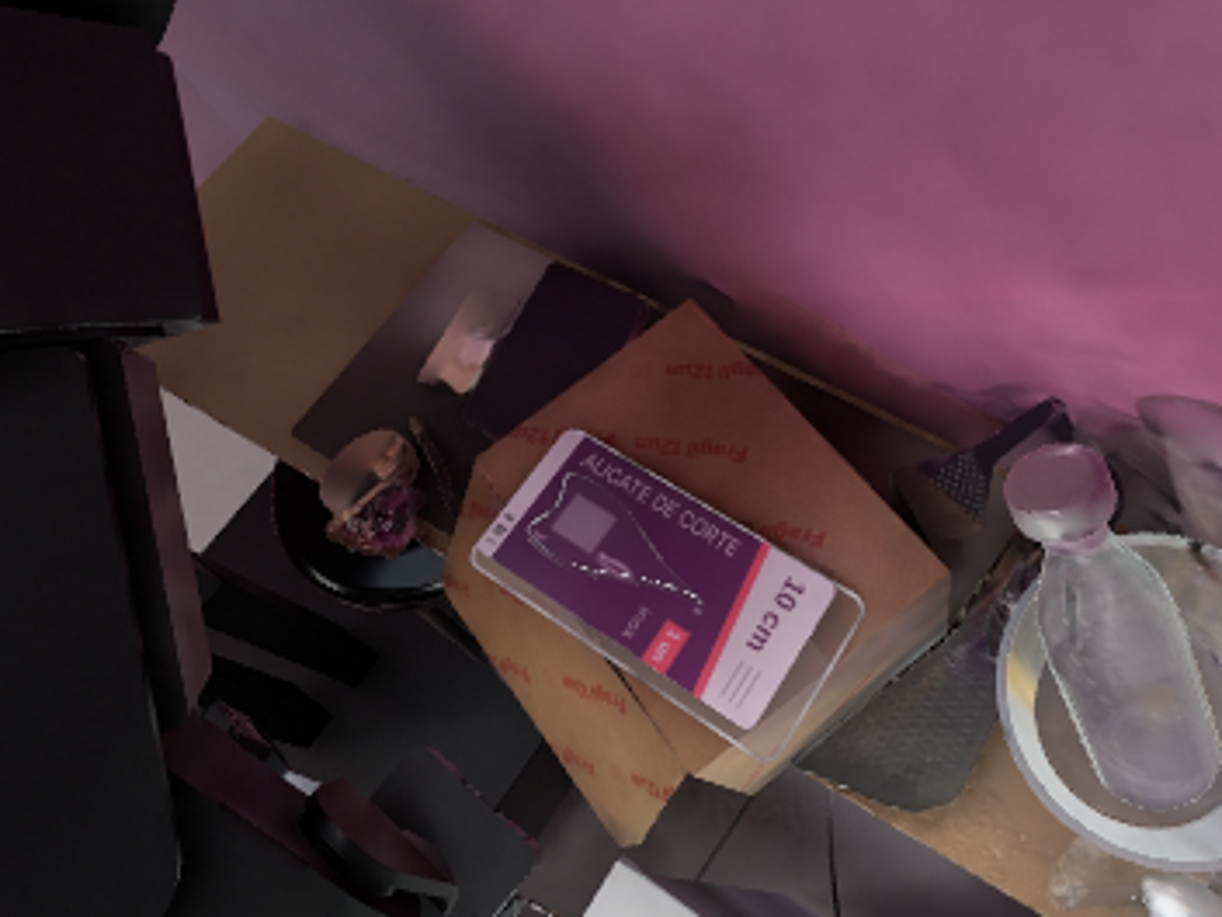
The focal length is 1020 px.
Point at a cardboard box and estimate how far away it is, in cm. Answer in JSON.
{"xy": [723, 460], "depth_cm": 57.3}
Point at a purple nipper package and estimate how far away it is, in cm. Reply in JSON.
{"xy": [702, 623], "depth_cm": 52.5}
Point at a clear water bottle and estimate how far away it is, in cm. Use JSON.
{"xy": [1105, 654], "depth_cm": 48.1}
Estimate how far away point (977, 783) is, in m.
0.60
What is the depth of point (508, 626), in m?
0.60
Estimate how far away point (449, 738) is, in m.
1.32
